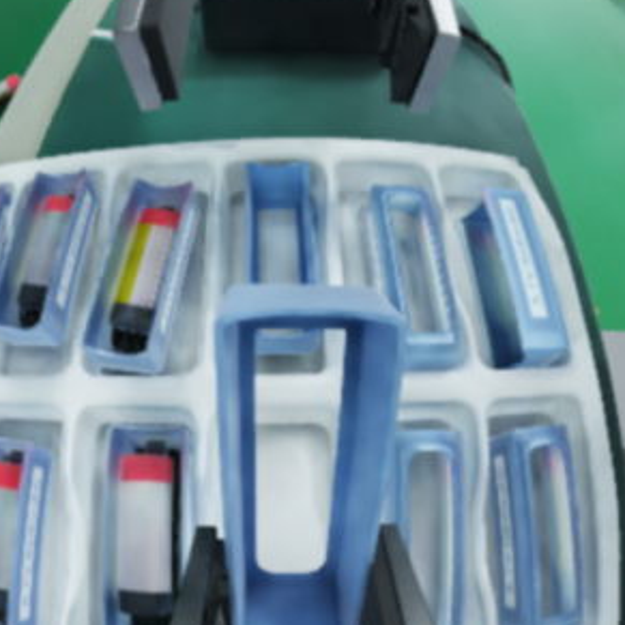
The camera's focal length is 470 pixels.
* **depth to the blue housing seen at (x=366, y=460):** 81 millimetres
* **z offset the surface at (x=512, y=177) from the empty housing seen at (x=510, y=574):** 72 millimetres
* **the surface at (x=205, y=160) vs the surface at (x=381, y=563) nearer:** the surface at (x=381, y=563)
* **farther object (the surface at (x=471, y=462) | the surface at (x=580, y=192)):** the surface at (x=580, y=192)
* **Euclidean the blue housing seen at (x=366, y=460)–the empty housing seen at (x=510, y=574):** 108 millimetres
